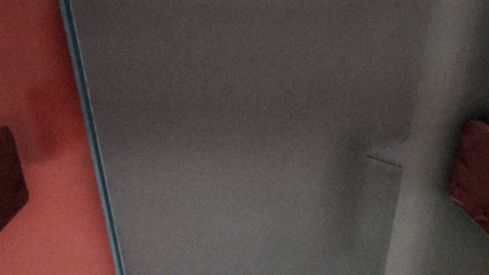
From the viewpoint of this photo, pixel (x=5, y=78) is 7.9 centimeters away.
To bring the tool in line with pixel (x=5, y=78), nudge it left.
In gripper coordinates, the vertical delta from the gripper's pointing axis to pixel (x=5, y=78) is 1.4 centimeters up.
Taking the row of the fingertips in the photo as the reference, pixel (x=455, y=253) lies below it.
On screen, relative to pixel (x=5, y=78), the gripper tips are lower.
